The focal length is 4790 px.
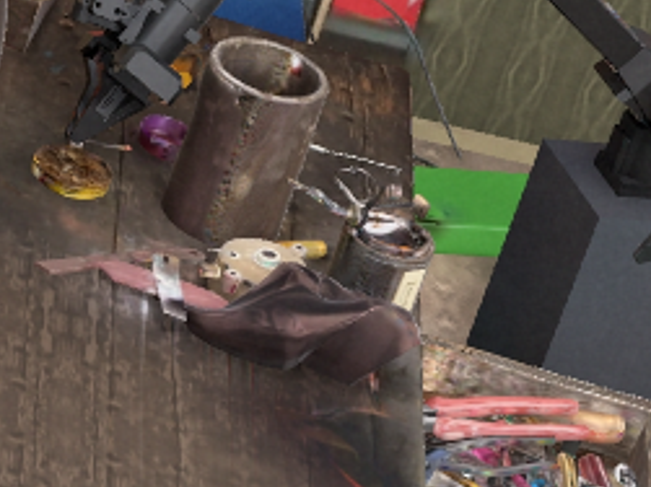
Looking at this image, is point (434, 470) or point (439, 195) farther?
point (439, 195)

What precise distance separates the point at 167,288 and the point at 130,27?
261 millimetres

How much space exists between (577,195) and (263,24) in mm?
500

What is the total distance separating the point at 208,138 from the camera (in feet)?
13.94

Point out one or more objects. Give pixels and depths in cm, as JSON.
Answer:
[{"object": "dark hollow cylinder", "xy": [252, 97], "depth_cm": 421.2}, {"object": "brown cloth rag", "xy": [341, 343], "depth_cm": 412.9}]

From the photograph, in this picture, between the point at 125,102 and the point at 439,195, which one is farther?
the point at 439,195

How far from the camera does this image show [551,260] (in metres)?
4.64

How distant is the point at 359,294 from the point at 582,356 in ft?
1.88

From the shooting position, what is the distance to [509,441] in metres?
4.26

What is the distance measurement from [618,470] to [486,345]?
1.543ft

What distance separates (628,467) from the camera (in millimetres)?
4308

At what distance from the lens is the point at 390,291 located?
4218 millimetres

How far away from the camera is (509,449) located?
4.31 metres

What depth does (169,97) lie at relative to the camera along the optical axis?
166.35 inches

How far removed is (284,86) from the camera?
431.4cm

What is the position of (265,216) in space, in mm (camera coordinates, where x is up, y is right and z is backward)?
(24, -53, -4282)

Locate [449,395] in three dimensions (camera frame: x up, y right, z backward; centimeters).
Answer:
(-13.7, 11.3, -433.4)
